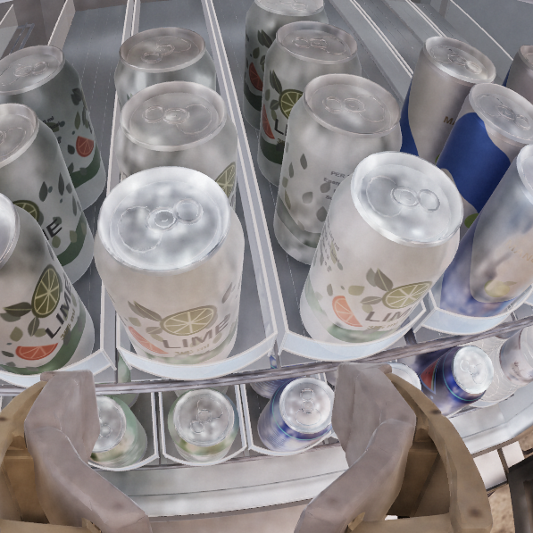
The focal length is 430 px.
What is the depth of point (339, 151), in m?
0.208
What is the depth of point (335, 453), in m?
0.494
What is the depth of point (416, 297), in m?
0.190
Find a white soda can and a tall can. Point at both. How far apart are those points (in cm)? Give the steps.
White soda can: pixel (162, 252), depth ≈ 16.6 cm
Tall can: pixel (522, 234), depth ≈ 17.6 cm
Gap in the image plane ≈ 17.3 cm
Depth gap = 17.6 − 16.6 = 1.0 cm
Straight-line distance = √(gap in the image plane² + depth gap²) = √(17.3² + 1.0²) = 17.3 cm
